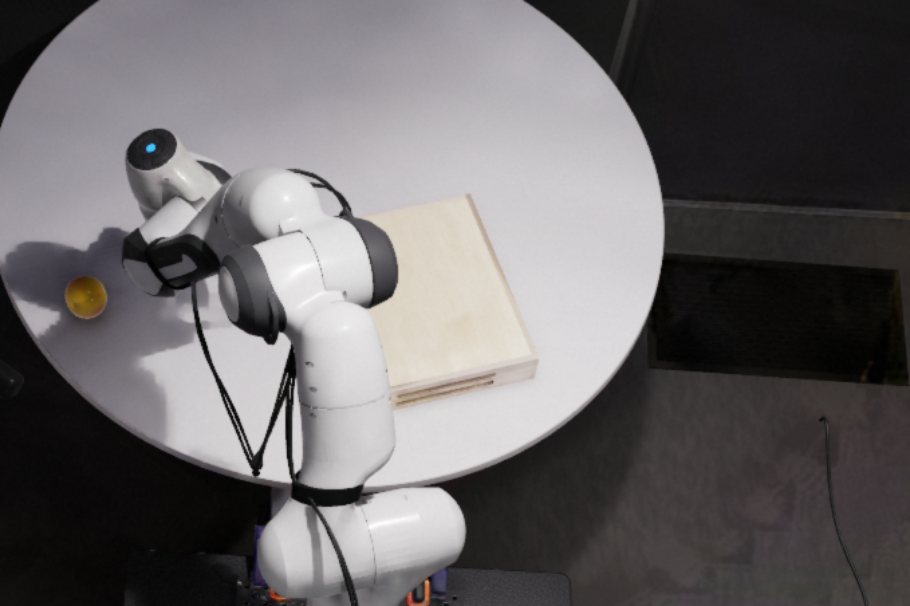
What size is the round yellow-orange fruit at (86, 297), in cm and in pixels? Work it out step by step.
True span ≈ 6.1 cm
Opposite edges: (86, 276), (86, 318)
Span in the image = 318 − 276 = 42 px
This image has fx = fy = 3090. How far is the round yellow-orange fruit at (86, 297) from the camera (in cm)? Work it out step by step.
Depth = focal length × true span / span in the image = 3090 × 6.1 / 42 = 448.8 cm
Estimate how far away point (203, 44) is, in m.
4.727
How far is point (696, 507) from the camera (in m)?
5.256
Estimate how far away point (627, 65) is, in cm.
530.0
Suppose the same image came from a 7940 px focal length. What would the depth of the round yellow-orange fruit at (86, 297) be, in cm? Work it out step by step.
Depth = focal length × true span / span in the image = 7940 × 6.1 / 42 = 1153.2 cm
